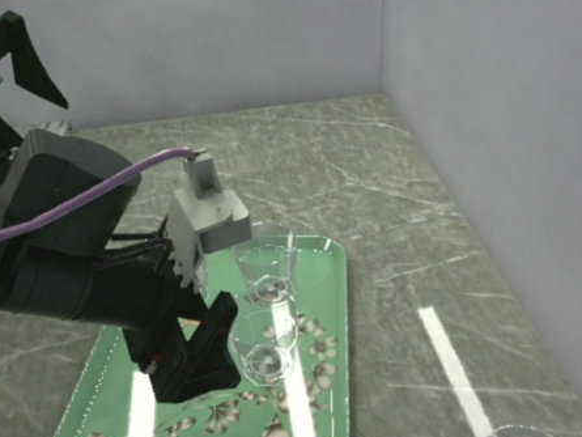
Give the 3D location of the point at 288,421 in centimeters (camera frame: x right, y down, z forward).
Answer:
(-0.3, 22.0, 56.2)

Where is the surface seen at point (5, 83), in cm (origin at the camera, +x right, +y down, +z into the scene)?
(-59.6, -28.3, 111.0)

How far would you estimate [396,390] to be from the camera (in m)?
0.586

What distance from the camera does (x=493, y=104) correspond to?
2.192ft

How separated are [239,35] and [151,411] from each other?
80.2 centimetres

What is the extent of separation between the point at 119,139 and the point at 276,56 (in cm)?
38.0

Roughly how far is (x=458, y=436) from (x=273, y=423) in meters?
0.195

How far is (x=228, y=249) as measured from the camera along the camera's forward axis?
0.789 m

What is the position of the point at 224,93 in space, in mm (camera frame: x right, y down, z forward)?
(-150, -282, 1186)

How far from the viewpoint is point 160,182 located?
0.956m

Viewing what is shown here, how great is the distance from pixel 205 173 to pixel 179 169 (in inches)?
23.88

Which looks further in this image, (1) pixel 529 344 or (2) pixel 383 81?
(2) pixel 383 81

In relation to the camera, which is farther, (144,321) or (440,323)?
(440,323)

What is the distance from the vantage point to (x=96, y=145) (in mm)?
363

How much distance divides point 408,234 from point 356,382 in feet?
0.904

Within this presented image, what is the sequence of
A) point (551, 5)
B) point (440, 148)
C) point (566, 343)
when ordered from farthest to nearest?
point (440, 148) → point (566, 343) → point (551, 5)

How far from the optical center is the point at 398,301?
690mm

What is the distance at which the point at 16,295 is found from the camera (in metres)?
0.341

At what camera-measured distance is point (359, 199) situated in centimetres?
87.2

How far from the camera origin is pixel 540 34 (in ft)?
1.784

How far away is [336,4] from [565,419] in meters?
0.885

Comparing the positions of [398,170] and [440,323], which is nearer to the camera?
[440,323]

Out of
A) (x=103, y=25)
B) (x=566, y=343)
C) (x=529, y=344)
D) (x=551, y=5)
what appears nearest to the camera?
(x=551, y=5)
